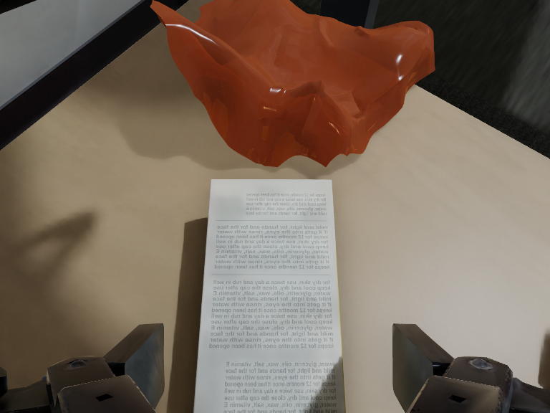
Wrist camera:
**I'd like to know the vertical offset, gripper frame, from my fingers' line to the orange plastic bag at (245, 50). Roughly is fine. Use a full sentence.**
To line the gripper up with the orange plastic bag at (245, 50) in its own frame, it must move 13 centimeters up.

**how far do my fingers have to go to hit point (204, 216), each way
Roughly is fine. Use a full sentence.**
The three-part move needed to put the fingertips on point (204, 216) is 3 centimeters to the left, 4 centimeters up and 7 centimeters forward.

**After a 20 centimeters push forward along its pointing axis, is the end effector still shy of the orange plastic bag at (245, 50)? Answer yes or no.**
No.

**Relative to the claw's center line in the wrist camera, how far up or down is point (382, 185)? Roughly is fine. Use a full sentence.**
The up/down move of the end effector in its own frame that lines it up with point (382, 185) is 6 centimeters up.

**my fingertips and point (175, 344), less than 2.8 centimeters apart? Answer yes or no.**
No.

